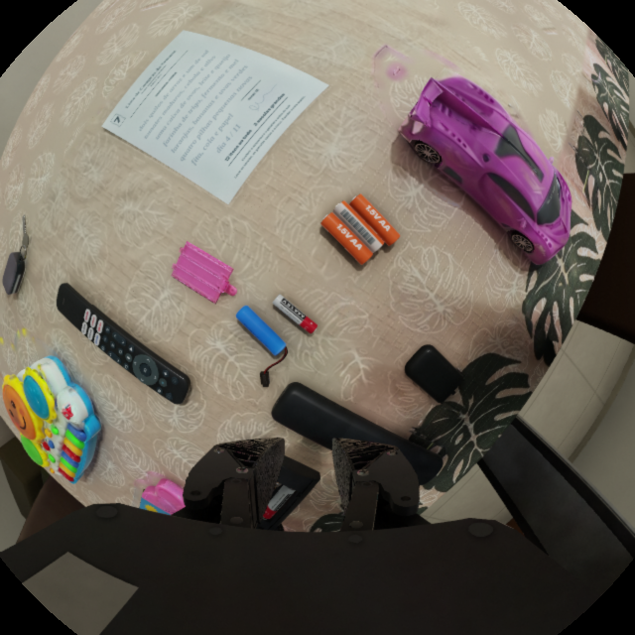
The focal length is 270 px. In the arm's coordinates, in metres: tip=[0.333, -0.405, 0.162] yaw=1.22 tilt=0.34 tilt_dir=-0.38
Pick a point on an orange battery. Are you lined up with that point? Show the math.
Orange battery: at (354, 217)
Spot straight below the gripper: (312, 380)
Offset right in the image ~ 0.035 m
Offset up in the image ~ 0.147 m
Image right, in the arm's axes = (cos(yaw), sin(yaw)) = (cos(1.22), sin(1.22)) = (0.344, 0.939)
Image up, in the arm's axes = (-sin(yaw), cos(yaw)) = (-0.939, 0.344)
Move = offset right * image right + offset up * image up = 0.035 * (0.344, 0.939) + 0.147 * (-0.939, 0.344) = (-0.126, 0.083) m
Goal = tip + move = (0.333, -0.405) + (-0.126, 0.083) = (0.207, -0.322) m
Distance to move = sqrt((-0.126)**2 + 0.083**2) = 0.151 m
Lined up (within 0.02 m)? 0.151 >= 0.02, so no
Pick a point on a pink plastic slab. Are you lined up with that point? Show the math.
Pink plastic slab: at (212, 273)
Spot straight below the gripper: (312, 380)
Offset right in the image ~ -0.089 m
Offset up in the image ~ 0.101 m
Image right, in the arm's axes = (cos(yaw), sin(yaw)) = (cos(1.22), sin(1.22)) = (0.344, 0.939)
Image up, in the arm's axes = (-sin(yaw), cos(yaw)) = (-0.939, 0.344)
Move = offset right * image right + offset up * image up = -0.089 * (0.344, 0.939) + 0.101 * (-0.939, 0.344) = (-0.125, -0.049) m
Goal = tip + move = (0.333, -0.405) + (-0.125, -0.049) = (0.208, -0.454) m
Distance to move = sqrt((-0.125)**2 + (-0.049)**2) = 0.134 m
Lined up (within 0.02 m)? 0.134 >= 0.02, so no
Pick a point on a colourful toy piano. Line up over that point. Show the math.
Colourful toy piano: at (31, 398)
Spot straight below the gripper: (312, 380)
Offset right in the image ~ -0.364 m
Offset up in the image ~ -0.033 m
Image right, in the arm's axes = (cos(yaw), sin(yaw)) = (cos(1.22), sin(1.22)) = (0.344, 0.939)
Image up, in the arm's axes = (-sin(yaw), cos(yaw)) = (-0.939, 0.344)
Move = offset right * image right + offset up * image up = -0.364 * (0.344, 0.939) + (-0.033) * (-0.939, 0.344) = (-0.094, -0.353) m
Goal = tip + move = (0.333, -0.405) + (-0.094, -0.353) = (0.239, -0.758) m
Distance to move = sqrt((-0.094)**2 + (-0.353)**2) = 0.365 m
Lined up already (within 0.02 m)? 0.365 >= 0.02, so no
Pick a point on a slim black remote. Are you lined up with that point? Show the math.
Slim black remote: at (73, 305)
Spot straight below the gripper: (312, 380)
Offset right in the image ~ -0.273 m
Offset up in the image ~ 0.078 m
Image right, in the arm's axes = (cos(yaw), sin(yaw)) = (cos(1.22), sin(1.22)) = (0.344, 0.939)
Image up, in the arm's axes = (-sin(yaw), cos(yaw)) = (-0.939, 0.344)
Move = offset right * image right + offset up * image up = -0.273 * (0.344, 0.939) + 0.078 * (-0.939, 0.344) = (-0.167, -0.230) m
Goal = tip + move = (0.333, -0.405) + (-0.167, -0.230) = (0.166, -0.635) m
Distance to move = sqrt((-0.167)**2 + (-0.230)**2) = 0.284 m
Lined up (within 0.02 m)? 0.284 >= 0.02, so no
